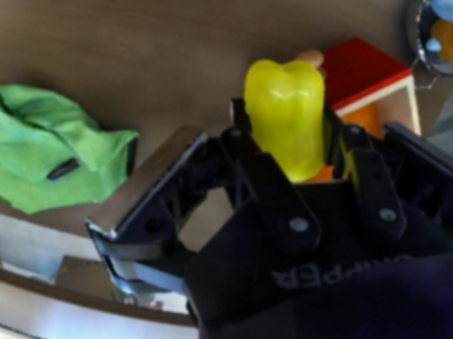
Prompt: Which way is the green cloth seen at (30, 146), left or right of the gripper jaws? Tell me briefly.
Response: Hmm, left.

Prompt: Does the plush elephant toy seen at (450, 28) lie closer than 15 inches to the tips of the claw? Write 1 for yes and 0 for no.
Response: 1

Prompt: How far past the fingertips, in the pointing direction, is the green cloth seen at (30, 146), in inches? Roughly is fine. Tell me briefly.
Response: 4 inches.

